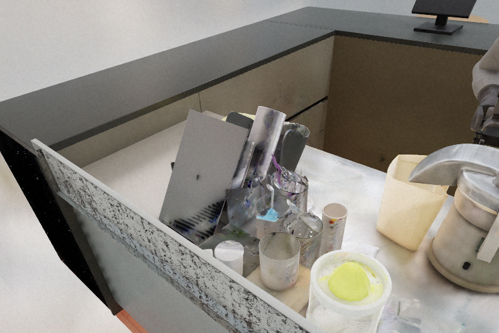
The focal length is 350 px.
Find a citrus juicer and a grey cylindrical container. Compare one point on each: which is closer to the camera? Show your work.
Citrus juicer: at (337, 284), depth ≈ 68.9 cm
Grey cylindrical container: at (281, 259), depth ≈ 85.4 cm
Compare the depths: 68.9 < 85.4
Closer to the camera: citrus juicer
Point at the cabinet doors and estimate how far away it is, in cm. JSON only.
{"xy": [303, 83], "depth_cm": 226.0}
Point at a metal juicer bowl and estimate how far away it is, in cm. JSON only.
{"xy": [465, 210], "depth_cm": 77.1}
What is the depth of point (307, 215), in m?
0.86
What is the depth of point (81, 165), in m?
1.37
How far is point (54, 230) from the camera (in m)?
1.78
